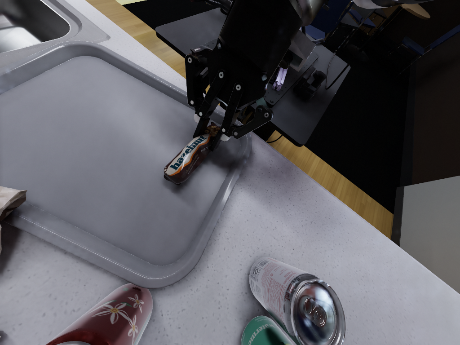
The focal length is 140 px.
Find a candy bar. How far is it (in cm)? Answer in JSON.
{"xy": [185, 159], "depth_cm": 20.1}
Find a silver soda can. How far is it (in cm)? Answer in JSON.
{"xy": [323, 320], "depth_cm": 12.1}
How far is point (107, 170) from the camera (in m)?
0.214
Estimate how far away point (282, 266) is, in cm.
16.8
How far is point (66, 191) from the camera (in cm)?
19.3
